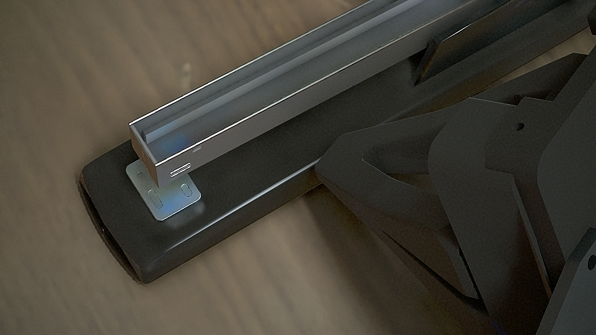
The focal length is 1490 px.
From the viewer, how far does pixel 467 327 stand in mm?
361

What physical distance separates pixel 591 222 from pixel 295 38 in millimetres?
110

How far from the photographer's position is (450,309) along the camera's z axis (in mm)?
365

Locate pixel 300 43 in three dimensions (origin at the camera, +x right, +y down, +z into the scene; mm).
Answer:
(1, -33, 398)

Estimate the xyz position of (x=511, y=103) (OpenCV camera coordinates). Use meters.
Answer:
(0.053, -0.016, 0.371)

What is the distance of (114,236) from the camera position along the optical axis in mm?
404

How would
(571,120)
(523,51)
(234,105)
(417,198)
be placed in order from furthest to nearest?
(523,51), (234,105), (417,198), (571,120)

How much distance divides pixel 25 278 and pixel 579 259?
167 mm

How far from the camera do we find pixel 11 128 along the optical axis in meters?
0.428

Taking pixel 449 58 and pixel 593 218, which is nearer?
pixel 593 218

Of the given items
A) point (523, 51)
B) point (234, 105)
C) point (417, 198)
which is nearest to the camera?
point (417, 198)

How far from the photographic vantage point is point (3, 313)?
0.406 m

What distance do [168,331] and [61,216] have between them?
0.046 metres

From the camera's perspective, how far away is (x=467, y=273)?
33.7 centimetres

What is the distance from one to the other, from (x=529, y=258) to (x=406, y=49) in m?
0.099

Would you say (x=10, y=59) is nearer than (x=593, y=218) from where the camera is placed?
No

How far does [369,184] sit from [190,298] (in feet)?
0.207

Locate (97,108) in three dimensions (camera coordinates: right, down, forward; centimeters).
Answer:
(-5.8, -1.7, 43.0)

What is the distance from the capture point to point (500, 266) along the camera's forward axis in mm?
331

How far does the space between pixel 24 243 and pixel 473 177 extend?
15.5cm

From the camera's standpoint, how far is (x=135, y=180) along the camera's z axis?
406mm

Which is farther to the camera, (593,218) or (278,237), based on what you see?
(278,237)

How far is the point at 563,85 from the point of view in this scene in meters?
0.356
